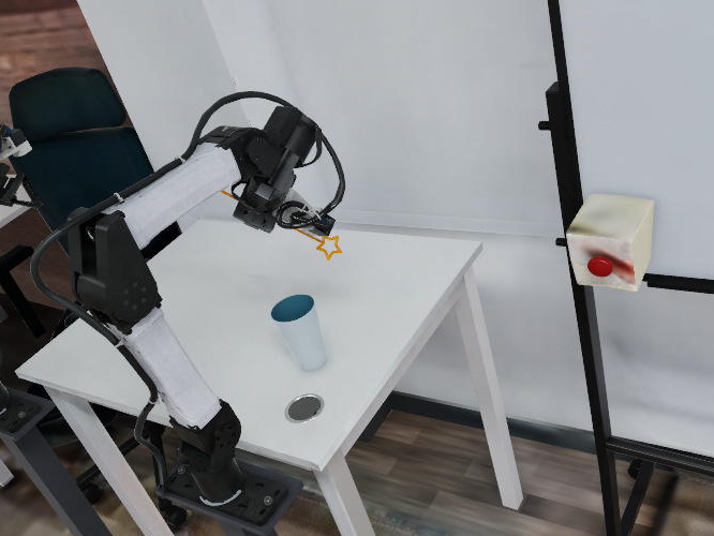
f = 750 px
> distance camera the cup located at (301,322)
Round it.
Somewhere near 1.2 metres.
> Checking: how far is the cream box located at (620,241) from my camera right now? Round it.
Depth: 1.0 metres.
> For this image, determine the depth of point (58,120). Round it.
About 2.1 metres.
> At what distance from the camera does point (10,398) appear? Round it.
Around 1.4 metres.
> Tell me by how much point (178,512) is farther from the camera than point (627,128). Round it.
1.1 metres, approximately.
